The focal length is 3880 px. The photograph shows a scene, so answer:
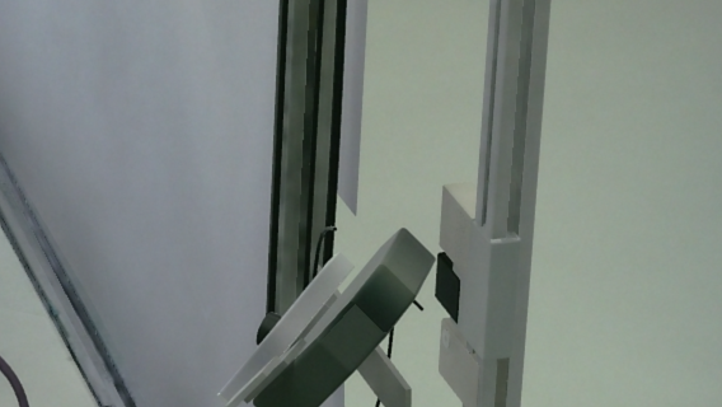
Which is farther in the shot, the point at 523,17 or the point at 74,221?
the point at 74,221

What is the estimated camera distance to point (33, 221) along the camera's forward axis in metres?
3.356

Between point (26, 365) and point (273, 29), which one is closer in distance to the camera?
point (273, 29)

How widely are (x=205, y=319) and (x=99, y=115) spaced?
0.298 metres

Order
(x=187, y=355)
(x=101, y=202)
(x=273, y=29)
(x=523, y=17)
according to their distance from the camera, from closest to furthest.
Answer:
(x=523, y=17)
(x=273, y=29)
(x=187, y=355)
(x=101, y=202)

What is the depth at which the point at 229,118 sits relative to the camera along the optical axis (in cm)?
277.5

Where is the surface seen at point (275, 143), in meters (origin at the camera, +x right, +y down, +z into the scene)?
(-0.055, -0.039, 2.489)

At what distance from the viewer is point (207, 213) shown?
2.852 meters

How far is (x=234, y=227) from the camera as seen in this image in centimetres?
279.0

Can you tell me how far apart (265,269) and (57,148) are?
57.7 centimetres

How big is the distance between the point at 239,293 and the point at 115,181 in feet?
1.091

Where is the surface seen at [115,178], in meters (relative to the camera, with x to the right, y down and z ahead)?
(-0.196, -0.020, 3.097)

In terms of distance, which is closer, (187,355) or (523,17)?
(523,17)

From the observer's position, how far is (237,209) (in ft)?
9.118

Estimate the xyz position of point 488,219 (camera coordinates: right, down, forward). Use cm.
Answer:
(8.1, 1.0, 247.2)

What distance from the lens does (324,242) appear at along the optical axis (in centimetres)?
247.8

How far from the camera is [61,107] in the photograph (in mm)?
3240

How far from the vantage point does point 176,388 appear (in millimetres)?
2985

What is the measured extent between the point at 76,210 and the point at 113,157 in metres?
0.144

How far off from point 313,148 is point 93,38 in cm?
69.2

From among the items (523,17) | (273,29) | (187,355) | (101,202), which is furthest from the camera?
(101,202)

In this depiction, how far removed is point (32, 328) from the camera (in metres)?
3.062

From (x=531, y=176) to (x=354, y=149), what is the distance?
125mm
